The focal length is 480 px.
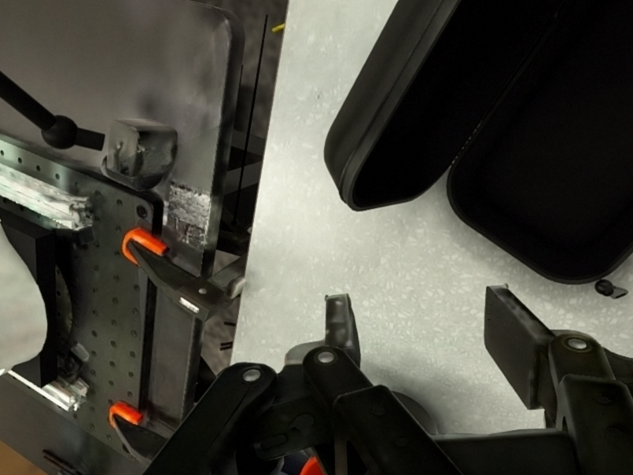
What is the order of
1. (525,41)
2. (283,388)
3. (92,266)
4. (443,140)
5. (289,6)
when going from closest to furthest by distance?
(283,388) → (525,41) → (443,140) → (289,6) → (92,266)

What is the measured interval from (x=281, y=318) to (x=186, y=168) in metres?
0.15

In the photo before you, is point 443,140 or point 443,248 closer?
point 443,140

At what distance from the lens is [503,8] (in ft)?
0.80

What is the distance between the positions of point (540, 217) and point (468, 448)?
235mm

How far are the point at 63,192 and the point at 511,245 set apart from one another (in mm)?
386

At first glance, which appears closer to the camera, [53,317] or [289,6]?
[289,6]

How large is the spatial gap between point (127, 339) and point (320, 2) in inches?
13.81

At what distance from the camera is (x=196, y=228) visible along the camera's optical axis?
40.9cm

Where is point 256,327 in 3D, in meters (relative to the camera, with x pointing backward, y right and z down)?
(-0.425, -0.052, 0.079)

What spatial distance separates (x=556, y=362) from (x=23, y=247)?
17.85 inches

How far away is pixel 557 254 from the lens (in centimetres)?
28.9

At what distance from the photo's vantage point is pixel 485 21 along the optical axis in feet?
0.81

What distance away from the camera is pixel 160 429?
511mm

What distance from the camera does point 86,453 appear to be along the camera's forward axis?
588 millimetres

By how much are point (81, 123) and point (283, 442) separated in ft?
1.32

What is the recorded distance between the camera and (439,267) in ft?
1.10

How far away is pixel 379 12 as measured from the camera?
0.994 feet

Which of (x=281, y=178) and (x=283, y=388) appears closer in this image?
(x=283, y=388)

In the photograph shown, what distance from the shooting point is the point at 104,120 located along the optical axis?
16.48 inches

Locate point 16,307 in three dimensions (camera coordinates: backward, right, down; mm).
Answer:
(-431, -266, 62)

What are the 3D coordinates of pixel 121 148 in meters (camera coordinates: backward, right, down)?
(-0.362, -0.146, -0.067)

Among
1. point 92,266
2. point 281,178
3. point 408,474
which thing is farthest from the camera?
point 92,266
